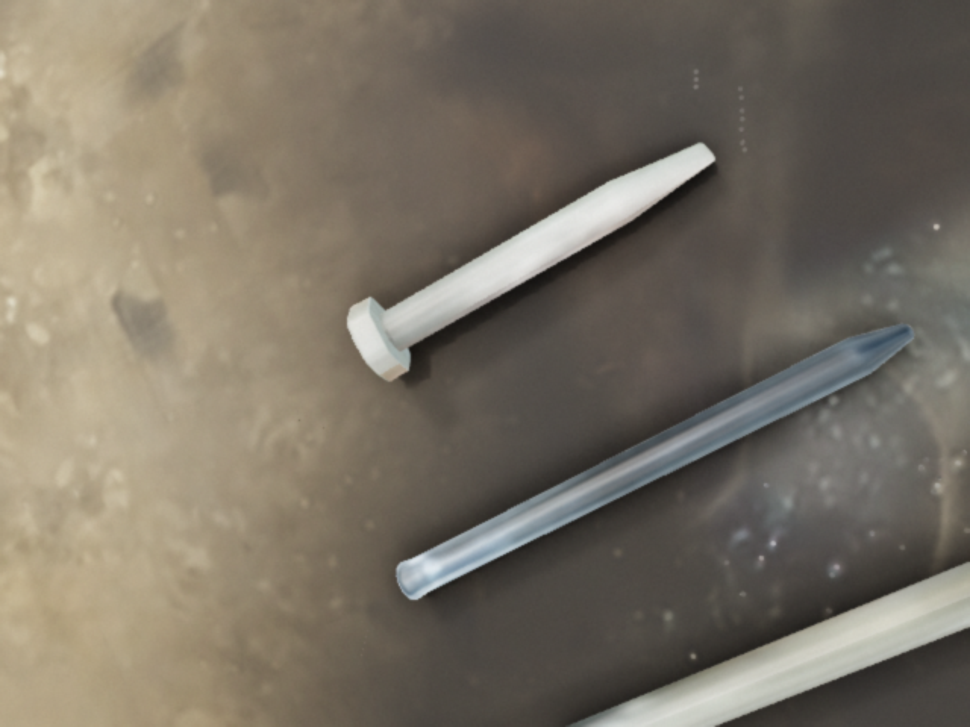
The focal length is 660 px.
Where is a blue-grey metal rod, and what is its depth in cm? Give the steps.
Position in the image: (735, 414)
Endpoints: (398, 586), (912, 329)
Size in the image = sqrt((912 - 398)^2 + (586 - 329)^2) = 575 px
Physical size ≈ 21.5 cm
Distance = focal length * physical size / size in the image = 660 * 21.5 / 575 = 24.7 cm
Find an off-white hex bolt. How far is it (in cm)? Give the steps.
Position in the image: (434, 312)
Endpoints: (359, 351), (704, 144)
Size in the image = sqrt((704 - 359)^2 + (351 - 144)^2) = 402 px
Physical size ≈ 15.5 cm
Distance = focal length * physical size / size in the image = 660 * 15.5 / 402 = 25.4 cm
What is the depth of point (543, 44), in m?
0.277
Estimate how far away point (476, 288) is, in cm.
26.1
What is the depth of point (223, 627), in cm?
30.9
